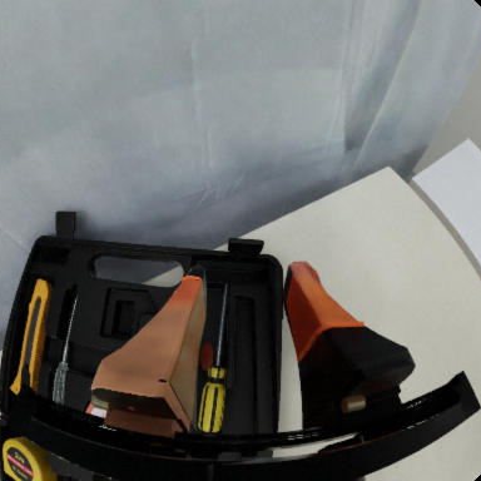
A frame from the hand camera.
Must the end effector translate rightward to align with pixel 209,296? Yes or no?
no
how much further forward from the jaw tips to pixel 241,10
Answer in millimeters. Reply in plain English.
Roughly 120 millimeters ahead of the tips.
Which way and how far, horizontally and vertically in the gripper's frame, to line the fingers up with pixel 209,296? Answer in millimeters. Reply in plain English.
You'd move 27 millimeters left and 69 millimeters down.
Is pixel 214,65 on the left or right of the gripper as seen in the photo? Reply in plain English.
Pixel 214,65? left.
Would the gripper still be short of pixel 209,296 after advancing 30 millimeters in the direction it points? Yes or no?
yes
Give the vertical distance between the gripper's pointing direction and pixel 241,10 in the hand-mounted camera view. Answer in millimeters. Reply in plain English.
173 millimeters up in the wrist view.
